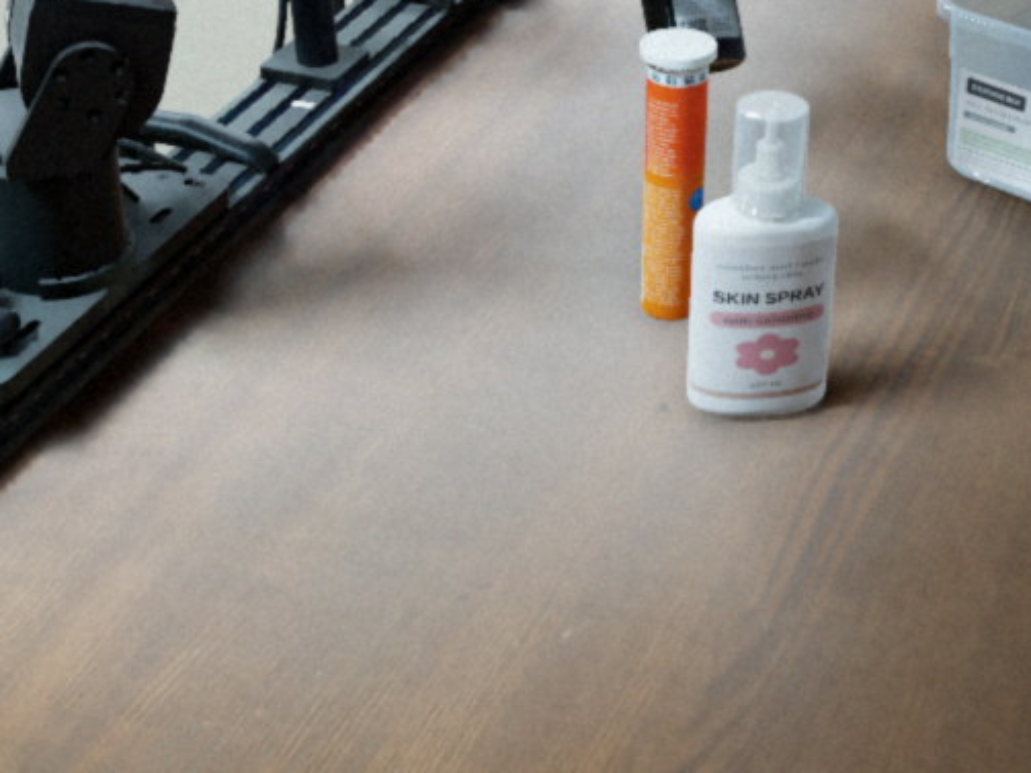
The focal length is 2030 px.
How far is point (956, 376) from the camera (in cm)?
91.5
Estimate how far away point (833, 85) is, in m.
1.18
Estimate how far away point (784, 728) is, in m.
0.72
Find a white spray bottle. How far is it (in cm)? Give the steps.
Location: (763, 277)
Edge pixels: (690, 302), (831, 308)
Span in pixels = √((831 − 690)² + (308 − 302)²) = 141 px
Physical span ≈ 6.1 cm
Distance = focal length × physical span ÷ span in pixels = 2030 × 6.1 ÷ 141 = 87.8 cm
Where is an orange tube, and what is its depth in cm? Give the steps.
Location: (667, 115)
Edge pixels: (643, 192), (702, 193)
Span in pixels = √((702 − 643)² + (193 − 192)²) = 59 px
Physical span ≈ 2.7 cm
Distance = focal length × physical span ÷ span in pixels = 2030 × 2.7 ÷ 59 = 92.9 cm
